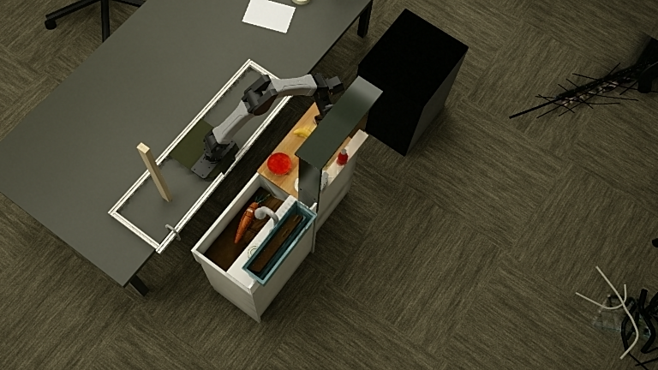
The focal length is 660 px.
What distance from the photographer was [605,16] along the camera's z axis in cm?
366.5

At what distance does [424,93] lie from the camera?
2.824 meters

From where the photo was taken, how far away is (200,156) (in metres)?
2.618

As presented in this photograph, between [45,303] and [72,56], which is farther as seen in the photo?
[72,56]

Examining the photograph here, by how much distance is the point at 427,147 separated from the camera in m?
3.309

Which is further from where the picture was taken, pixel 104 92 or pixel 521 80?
pixel 521 80

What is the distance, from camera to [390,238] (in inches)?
122.85

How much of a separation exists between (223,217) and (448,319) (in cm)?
115.2

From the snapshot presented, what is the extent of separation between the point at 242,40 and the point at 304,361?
55.89 inches

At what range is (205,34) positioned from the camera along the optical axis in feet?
9.374

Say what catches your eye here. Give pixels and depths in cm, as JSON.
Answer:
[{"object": "brown rectangular slab", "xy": [272, 249], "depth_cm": 232.8}, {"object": "paper", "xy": [276, 18], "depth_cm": 290.4}, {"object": "orange carrot", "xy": [243, 222], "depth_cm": 261.2}, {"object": "red plate", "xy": [278, 163], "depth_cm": 262.4}]

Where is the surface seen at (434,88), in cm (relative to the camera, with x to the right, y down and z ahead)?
(45.3, -41.3, 283.6)

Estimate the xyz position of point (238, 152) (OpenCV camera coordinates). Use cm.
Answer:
(-35.9, -12.8, 263.4)

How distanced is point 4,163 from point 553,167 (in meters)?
2.493

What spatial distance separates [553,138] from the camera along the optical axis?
132.42 inches

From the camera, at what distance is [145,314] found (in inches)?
115.39

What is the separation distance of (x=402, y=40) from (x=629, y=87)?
1.376m

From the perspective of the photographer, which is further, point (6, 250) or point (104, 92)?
point (6, 250)
